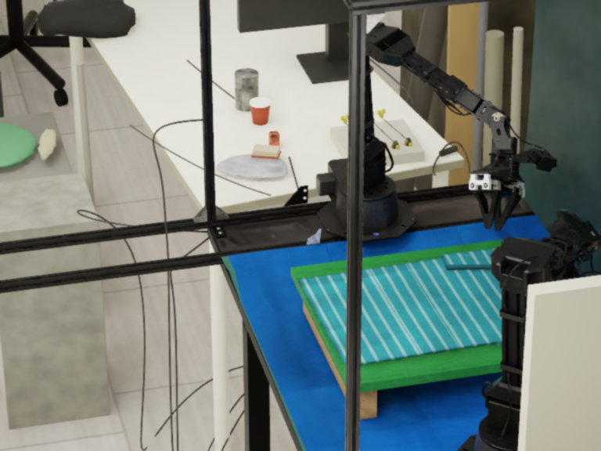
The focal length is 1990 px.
1. What is the depth value of the green platform seen at (391, 370)?
It's roughly 3.70 m from the lens.
2. From the camera's point of view, is the red cup seen at (262, 115) more than 3.1 m away? Yes or no?
yes
3. Quick one: depth of the cream rectangular block seen at (274, 152)?
Estimated at 4.65 m.
4. how far is the green platform seen at (391, 370) from the spot at pixel (472, 256) in real life
Somewhere around 0.44 m.
5. depth from camera for the spot at pixel (271, 173)
It's about 4.60 m away.
6. Give an estimate of the distance between the red cup seen at (262, 115) and the cream rectangular block seen at (274, 152).
roughly 0.21 m
7. What's the camera depth reading for the jar seen at (250, 78)?
4.87 m from the camera.
